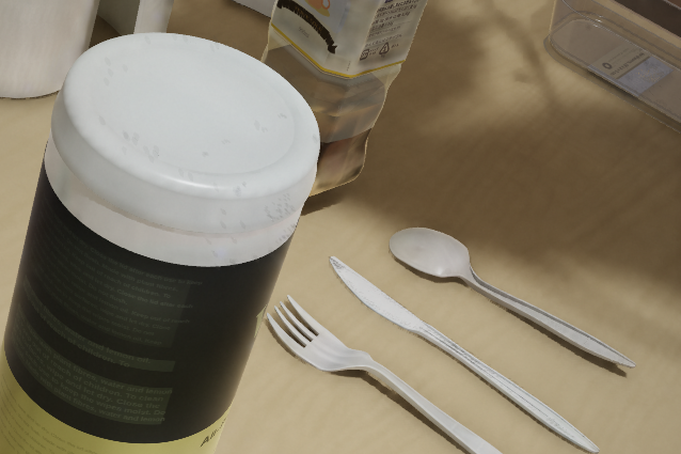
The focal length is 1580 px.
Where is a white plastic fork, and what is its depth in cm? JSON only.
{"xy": [339, 356], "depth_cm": 74.4}
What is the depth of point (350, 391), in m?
0.732
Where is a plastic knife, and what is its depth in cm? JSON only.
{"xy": [361, 293], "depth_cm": 78.3}
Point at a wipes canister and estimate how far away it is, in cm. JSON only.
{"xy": [124, 401], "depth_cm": 51.7}
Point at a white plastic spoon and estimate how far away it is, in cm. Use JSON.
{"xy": [430, 248], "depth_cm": 81.0}
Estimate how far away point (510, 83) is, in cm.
97.8
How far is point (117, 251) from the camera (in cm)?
48.0
